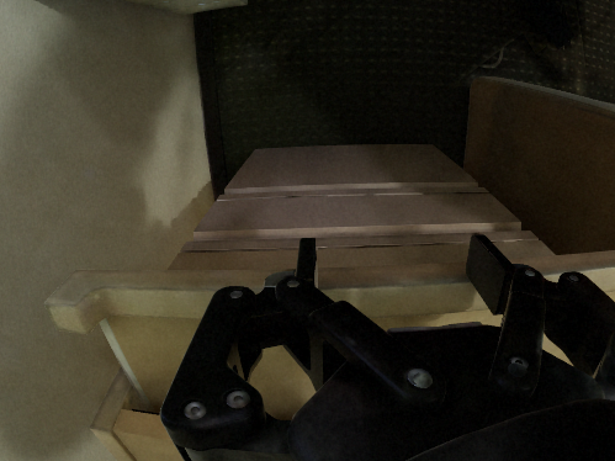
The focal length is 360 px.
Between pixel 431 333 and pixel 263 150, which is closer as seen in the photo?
pixel 431 333

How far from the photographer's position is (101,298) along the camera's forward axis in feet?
0.56

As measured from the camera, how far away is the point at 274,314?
0.372ft

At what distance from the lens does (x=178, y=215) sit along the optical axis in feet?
1.90

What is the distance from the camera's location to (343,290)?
162 millimetres

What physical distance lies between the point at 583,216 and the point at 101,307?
0.48 meters

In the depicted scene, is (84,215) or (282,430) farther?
(84,215)

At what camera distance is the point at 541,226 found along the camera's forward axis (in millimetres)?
443

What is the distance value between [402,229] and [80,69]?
0.39 m

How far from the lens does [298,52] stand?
71.9 centimetres

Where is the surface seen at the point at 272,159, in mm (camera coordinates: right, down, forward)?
(-65, -132, 655)

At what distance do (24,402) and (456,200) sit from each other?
0.52 meters

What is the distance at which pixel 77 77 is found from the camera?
29.8cm

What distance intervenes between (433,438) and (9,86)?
351mm

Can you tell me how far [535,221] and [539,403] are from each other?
1.616 feet

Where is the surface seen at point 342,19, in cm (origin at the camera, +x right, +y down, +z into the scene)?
(7.0, -46.0, 68.1)

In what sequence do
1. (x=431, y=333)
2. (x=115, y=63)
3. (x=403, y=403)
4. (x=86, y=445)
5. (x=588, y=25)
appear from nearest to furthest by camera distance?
(x=403, y=403), (x=431, y=333), (x=86, y=445), (x=115, y=63), (x=588, y=25)

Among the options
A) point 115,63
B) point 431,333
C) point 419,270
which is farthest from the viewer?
point 115,63

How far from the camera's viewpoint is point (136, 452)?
19.4 centimetres

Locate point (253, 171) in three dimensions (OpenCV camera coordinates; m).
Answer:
(-0.091, -0.098, 0.590)

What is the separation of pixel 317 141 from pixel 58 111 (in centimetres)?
60.2

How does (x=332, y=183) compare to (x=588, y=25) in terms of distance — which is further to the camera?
(x=588, y=25)

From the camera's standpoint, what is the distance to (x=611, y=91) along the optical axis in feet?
2.24
